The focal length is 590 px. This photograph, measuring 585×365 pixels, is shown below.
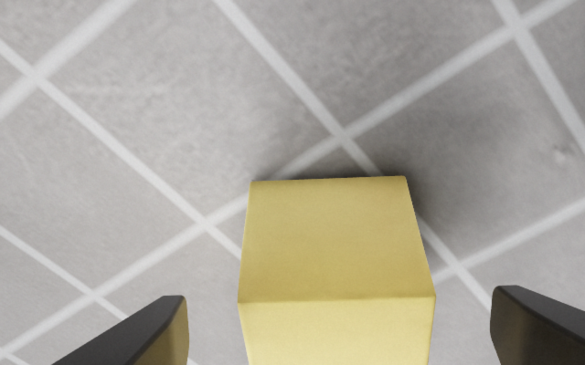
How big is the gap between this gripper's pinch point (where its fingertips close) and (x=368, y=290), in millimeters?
11

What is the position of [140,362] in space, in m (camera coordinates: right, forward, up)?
(-0.020, 0.079, -0.024)

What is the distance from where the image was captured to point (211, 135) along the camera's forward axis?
0.122 m

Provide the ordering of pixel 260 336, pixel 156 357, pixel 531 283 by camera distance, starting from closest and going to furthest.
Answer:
pixel 156 357
pixel 260 336
pixel 531 283

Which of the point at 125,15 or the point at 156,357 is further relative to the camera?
the point at 125,15

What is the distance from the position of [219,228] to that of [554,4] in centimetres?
8.3

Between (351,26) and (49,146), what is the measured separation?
0.067m

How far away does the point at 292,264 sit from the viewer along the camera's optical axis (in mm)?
108

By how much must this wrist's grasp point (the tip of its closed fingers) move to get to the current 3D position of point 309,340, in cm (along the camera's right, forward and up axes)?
(-0.6, -0.1, -0.4)

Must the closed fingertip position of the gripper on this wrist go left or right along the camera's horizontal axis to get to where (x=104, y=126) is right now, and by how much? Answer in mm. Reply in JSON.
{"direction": "left", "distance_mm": 47}

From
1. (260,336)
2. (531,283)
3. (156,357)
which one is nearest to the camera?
(156,357)

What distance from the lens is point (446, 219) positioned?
13.5cm

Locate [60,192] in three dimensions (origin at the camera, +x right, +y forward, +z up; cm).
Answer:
(-5.2, 13.2, -0.2)

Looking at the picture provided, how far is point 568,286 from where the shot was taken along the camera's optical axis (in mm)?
148

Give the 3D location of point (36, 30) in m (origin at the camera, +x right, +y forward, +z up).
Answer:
(-0.047, 0.109, 0.028)

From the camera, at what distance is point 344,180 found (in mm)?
127

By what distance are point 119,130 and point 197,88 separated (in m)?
0.020

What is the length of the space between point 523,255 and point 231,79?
0.267 ft

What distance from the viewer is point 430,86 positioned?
0.116m

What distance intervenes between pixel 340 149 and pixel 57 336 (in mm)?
97

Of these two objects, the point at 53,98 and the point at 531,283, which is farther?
the point at 531,283

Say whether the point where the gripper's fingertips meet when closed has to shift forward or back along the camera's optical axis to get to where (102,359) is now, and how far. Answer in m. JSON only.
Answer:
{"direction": "back", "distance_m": 0.032}

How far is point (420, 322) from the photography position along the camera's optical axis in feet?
0.342

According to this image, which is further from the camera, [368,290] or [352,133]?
[352,133]

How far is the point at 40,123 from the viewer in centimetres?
12.1

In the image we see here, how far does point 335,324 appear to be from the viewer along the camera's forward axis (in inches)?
4.11
